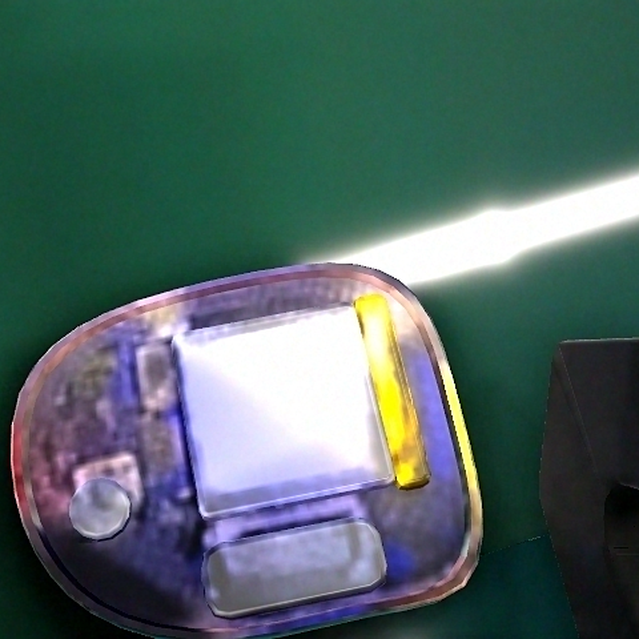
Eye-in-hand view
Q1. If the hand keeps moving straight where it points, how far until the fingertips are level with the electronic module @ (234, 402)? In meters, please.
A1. 0.009m

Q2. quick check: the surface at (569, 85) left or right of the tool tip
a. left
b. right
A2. b

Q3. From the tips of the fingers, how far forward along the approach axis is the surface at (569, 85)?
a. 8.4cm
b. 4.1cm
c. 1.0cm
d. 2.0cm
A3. b

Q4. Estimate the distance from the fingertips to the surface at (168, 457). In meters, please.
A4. 0.011m

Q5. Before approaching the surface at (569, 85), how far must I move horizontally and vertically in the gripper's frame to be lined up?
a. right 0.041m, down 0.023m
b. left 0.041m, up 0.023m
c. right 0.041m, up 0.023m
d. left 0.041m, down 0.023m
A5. c

